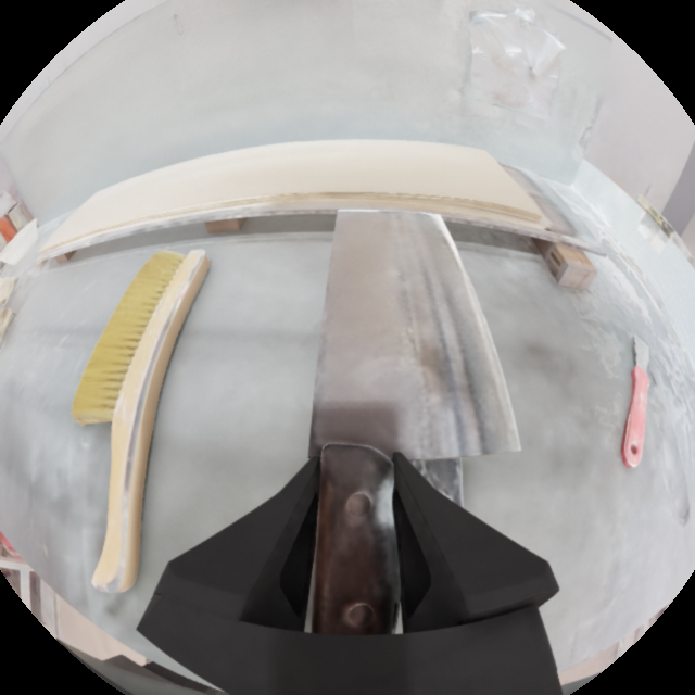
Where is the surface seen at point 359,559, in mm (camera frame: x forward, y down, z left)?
(78, 72, -4)

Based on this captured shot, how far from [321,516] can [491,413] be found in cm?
8.6

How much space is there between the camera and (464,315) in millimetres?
153

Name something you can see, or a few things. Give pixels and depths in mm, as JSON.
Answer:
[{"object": "clear plastic bag", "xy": [514, 78], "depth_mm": 296}, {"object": "steel cleaver", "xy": [411, 368], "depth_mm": 133}, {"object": "long cream slab", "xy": [261, 162], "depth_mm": 358}, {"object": "long board", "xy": [550, 203], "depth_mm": 316}, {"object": "yellow bristle brush", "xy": [108, 374], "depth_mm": 192}, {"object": "red handled scraper", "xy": [635, 432], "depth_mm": 157}]

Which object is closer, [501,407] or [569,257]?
[501,407]

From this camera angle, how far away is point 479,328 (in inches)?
5.81

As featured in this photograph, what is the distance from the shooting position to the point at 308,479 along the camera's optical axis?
8.4 cm

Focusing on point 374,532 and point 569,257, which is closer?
point 374,532

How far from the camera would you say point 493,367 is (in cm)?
13.2

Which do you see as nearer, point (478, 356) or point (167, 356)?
point (478, 356)

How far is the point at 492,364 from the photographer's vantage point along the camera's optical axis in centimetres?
13.3

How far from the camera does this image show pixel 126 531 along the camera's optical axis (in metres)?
0.125

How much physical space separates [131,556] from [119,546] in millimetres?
11

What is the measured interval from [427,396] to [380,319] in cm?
5.0

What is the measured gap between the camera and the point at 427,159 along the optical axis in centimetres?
34.4

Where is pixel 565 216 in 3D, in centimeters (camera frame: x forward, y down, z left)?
(29.6, -19.0, -31.6)

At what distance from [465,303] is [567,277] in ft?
0.703

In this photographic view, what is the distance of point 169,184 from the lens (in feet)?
1.164
